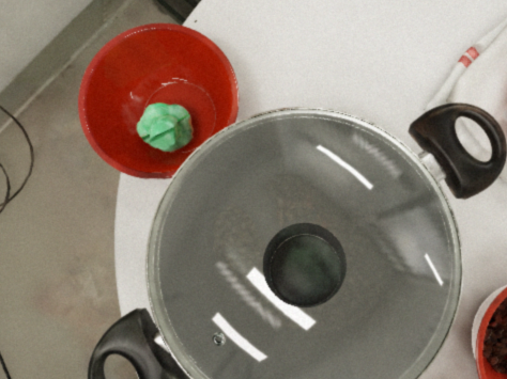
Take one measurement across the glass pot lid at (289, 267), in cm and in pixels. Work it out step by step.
Real size ≈ 24.5 cm
Endpoints: (145, 267), (462, 267)
Apparent size = 462 - 145 = 317 px
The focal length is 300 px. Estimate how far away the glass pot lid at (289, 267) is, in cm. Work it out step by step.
Depth = focal length × real size / apparent size = 300 × 24.5 / 317 = 23.2 cm
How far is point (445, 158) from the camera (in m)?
0.244
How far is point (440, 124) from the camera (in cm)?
24.4
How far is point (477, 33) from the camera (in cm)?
36.3
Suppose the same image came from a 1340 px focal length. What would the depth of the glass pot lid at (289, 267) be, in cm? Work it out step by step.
Depth = focal length × real size / apparent size = 1340 × 24.5 / 317 = 103.6 cm
